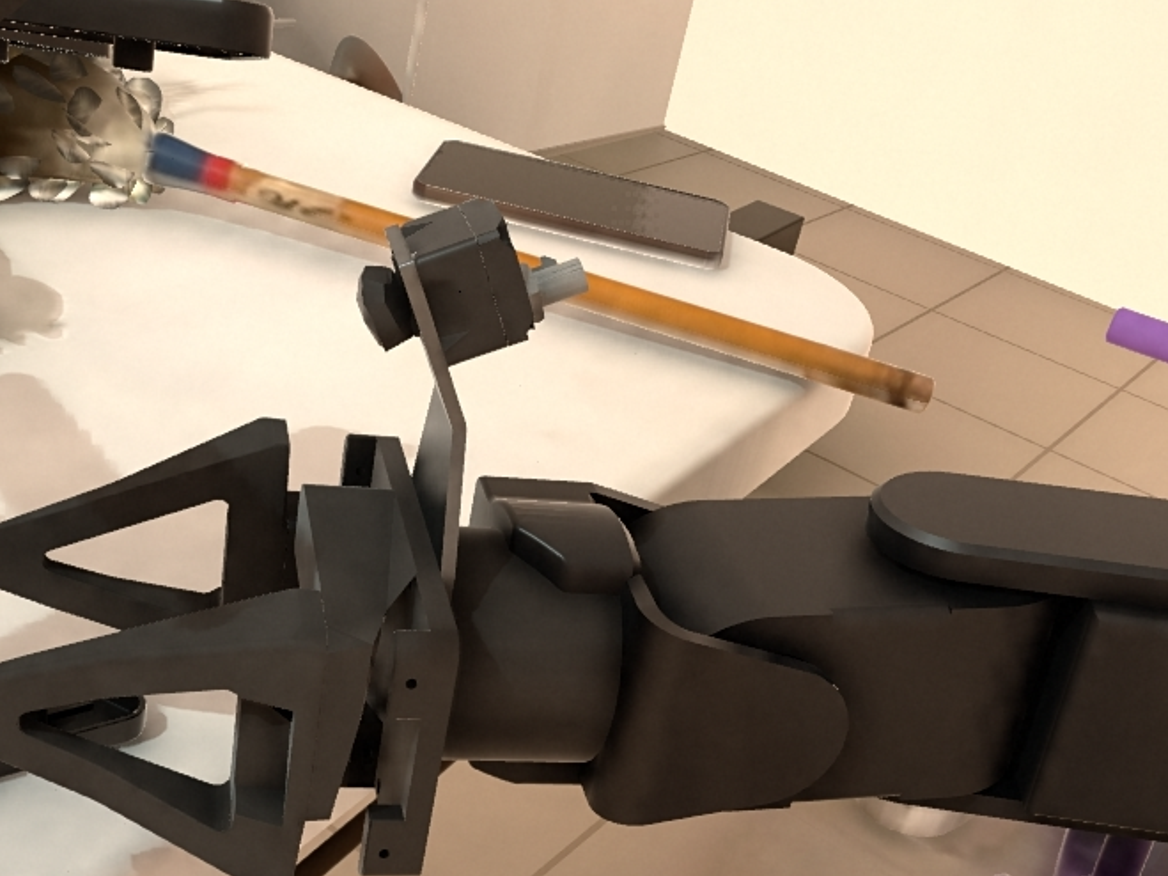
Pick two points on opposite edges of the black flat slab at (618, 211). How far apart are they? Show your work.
Actual span ~ 16.9 cm
Opposite edges: (424, 166), (726, 237)
Span in pixels = sqrt((726 - 424)**2 + (237 - 166)**2) = 310 px
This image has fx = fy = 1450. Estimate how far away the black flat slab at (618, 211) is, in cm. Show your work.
Depth = focal length * actual span / span in pixels = 1450 * 16.9 / 310 = 79.0 cm
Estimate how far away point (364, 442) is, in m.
0.372
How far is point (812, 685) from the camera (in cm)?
33.2
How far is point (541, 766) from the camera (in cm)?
35.9
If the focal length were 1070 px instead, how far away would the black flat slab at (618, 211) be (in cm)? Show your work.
Depth = focal length * actual span / span in pixels = 1070 * 16.9 / 310 = 58.3 cm
